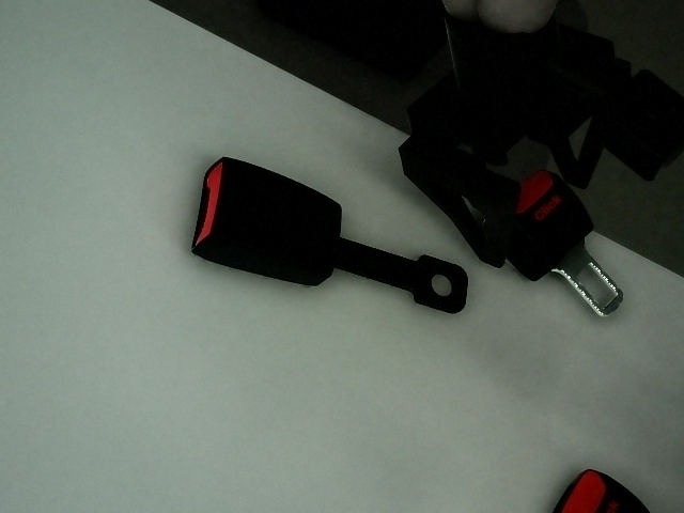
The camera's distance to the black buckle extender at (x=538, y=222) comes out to 106.8 centimetres.
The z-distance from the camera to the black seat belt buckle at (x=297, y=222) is 101.6 centimetres.
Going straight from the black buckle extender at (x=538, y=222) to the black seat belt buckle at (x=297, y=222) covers 14.1 centimetres.
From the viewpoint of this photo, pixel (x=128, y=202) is 101.9 centimetres away.
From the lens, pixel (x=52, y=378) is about 97.0 centimetres away.
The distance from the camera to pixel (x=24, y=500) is 94.3 centimetres.
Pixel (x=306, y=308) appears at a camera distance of 103.4 centimetres.
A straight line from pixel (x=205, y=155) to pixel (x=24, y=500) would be 21.7 centimetres long.
